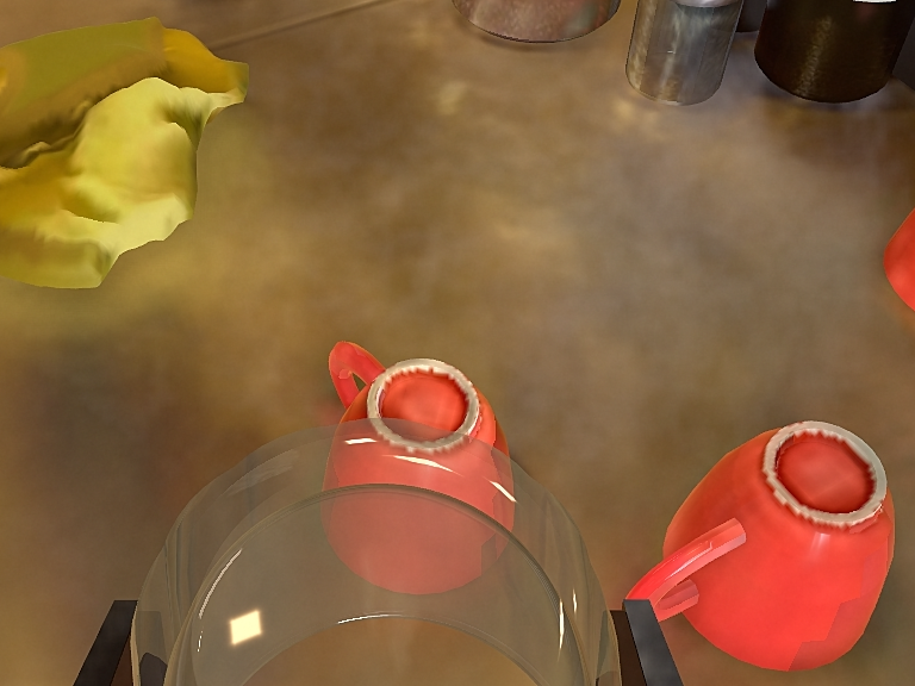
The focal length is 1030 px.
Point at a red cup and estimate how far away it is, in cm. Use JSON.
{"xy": [766, 557], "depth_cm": 27.9}
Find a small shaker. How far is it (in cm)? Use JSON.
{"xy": [663, 72], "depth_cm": 45.9}
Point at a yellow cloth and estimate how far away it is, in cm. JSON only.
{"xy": [57, 132], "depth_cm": 41.5}
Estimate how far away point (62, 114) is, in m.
0.416
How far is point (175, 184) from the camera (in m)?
0.404
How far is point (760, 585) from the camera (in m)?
0.283
